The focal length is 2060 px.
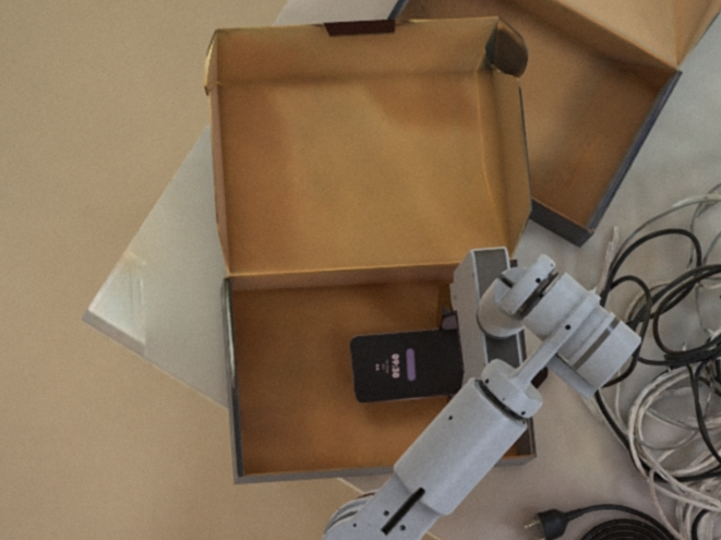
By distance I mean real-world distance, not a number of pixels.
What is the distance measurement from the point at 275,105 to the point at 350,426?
387 millimetres

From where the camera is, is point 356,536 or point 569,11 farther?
point 569,11

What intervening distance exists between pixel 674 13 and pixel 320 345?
1.955 feet

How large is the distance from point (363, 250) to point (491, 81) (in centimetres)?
25.7

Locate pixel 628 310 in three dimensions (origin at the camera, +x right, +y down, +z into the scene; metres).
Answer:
(0.324, 0.049, 2.489)

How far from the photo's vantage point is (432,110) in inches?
95.79

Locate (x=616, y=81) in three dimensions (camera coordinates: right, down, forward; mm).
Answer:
(318, -234, 2555)

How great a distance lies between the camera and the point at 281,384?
7.960 feet

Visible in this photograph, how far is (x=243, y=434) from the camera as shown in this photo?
2408 millimetres

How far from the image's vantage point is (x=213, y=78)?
7.822 feet

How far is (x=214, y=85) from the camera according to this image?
2.395 m

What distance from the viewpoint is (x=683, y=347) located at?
2.466 meters

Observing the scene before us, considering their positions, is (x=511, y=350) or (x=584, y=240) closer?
(x=511, y=350)

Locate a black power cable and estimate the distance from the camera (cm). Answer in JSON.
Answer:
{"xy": [552, 528], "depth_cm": 239.2}

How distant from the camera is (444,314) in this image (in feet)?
7.852

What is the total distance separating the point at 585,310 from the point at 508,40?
0.536m

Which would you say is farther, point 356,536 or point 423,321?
point 423,321

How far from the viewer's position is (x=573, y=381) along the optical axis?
199.1cm
